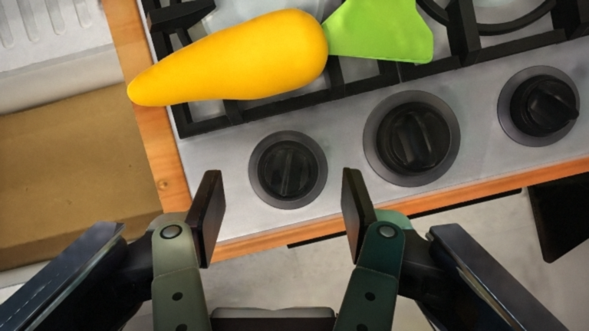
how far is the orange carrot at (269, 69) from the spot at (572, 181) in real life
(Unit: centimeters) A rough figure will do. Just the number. 90
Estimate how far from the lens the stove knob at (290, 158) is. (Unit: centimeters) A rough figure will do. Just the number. 19
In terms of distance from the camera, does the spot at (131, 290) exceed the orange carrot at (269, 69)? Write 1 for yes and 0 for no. 0
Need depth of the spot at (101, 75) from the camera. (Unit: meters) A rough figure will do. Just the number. 0.29
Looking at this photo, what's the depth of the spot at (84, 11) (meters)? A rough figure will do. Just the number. 0.22
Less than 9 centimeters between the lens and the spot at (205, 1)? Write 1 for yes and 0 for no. 0
